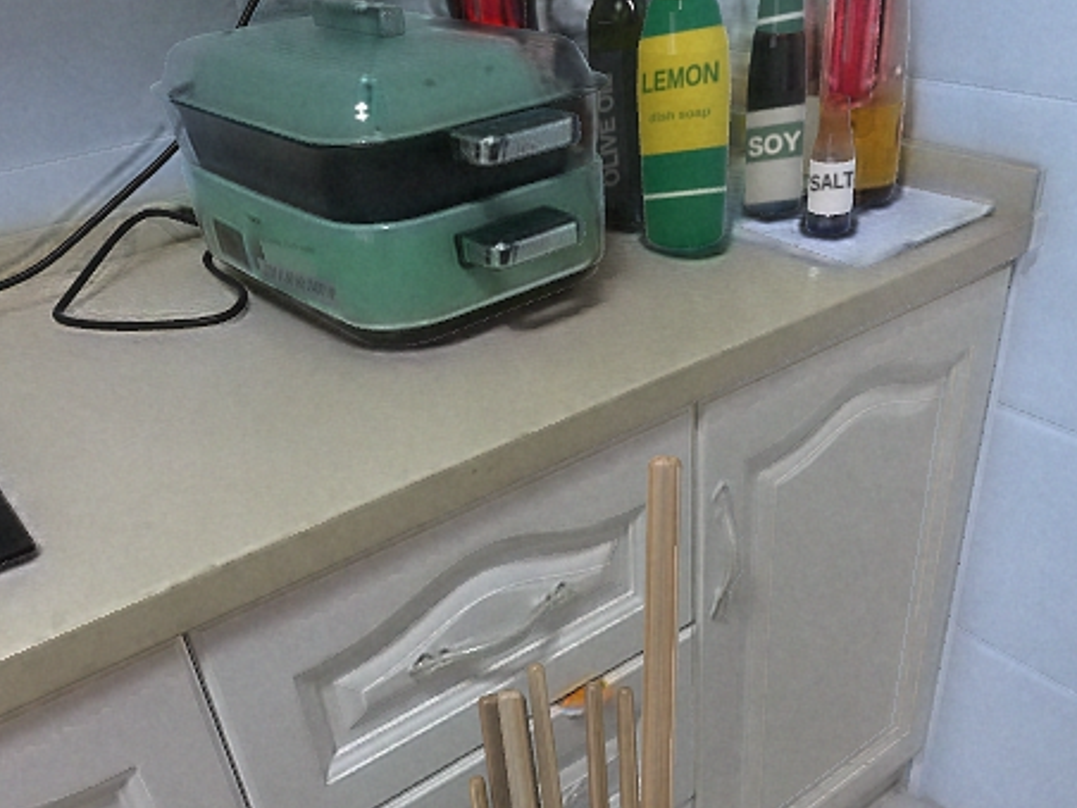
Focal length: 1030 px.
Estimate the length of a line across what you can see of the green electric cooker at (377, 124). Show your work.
Real span ~ 26.1 cm
Opposite edges: (374, 343), (380, 2)
Apparent span = sqrt((380 - 374)**2 + (343 - 2)**2) = 341 px
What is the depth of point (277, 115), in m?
0.750
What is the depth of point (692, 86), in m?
0.869
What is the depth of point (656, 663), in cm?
17.2
